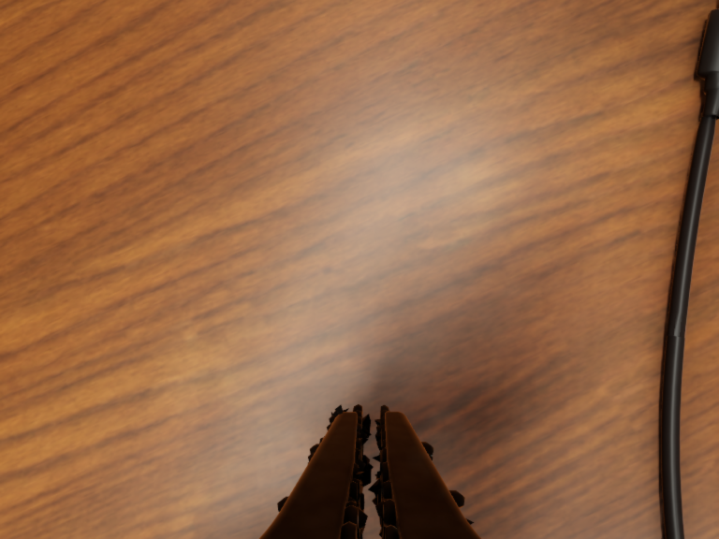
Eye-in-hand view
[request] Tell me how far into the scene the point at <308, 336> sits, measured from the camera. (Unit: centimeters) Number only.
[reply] 15.4
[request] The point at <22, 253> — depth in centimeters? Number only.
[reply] 16.2
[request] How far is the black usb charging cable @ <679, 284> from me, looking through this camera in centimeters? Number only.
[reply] 14.5
